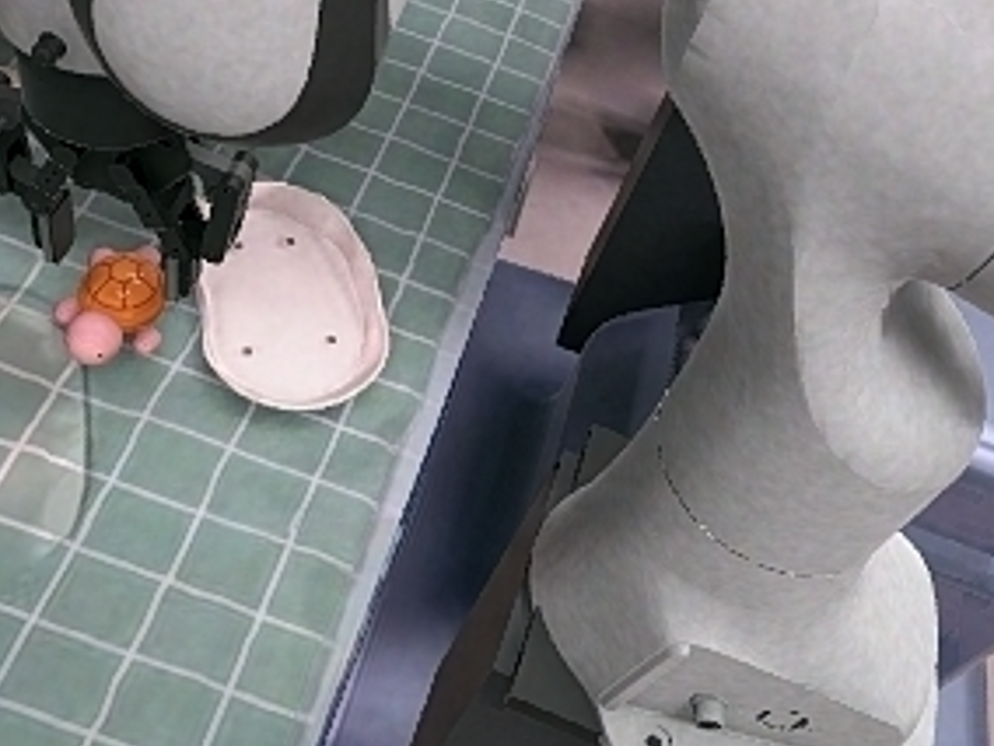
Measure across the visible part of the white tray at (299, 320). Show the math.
Actual span ≈ 10.6 cm
Opposite edges: (196, 295), (381, 295)
Span in the image = 381 − 196 = 185 px
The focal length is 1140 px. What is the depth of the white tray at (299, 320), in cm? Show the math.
Distance from the camera = focal length × actual span ÷ span in the image = 1140 × 10.6 ÷ 185 = 65.3 cm
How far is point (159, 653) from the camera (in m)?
0.523
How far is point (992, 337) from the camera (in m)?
0.762
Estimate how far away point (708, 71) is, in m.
0.345
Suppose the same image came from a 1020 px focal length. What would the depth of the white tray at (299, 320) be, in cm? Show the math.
Distance from the camera = focal length × actual span ÷ span in the image = 1020 × 10.6 ÷ 185 = 58.4 cm
